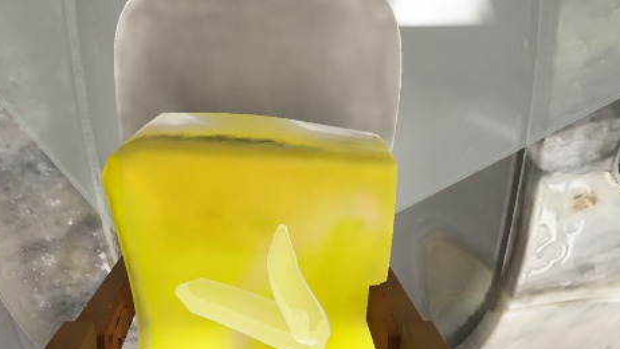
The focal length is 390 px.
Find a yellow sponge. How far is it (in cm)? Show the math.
Position in the image: (224, 230)
Endpoints: (130, 281), (382, 281)
Apparent size = 382 - 130 = 252 px
Real size ≈ 6.9 cm
Distance from the camera = focal length · real size / apparent size = 390 · 6.9 / 252 = 10.7 cm
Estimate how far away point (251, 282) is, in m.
0.106
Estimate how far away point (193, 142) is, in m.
0.094
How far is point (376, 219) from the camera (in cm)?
10.1
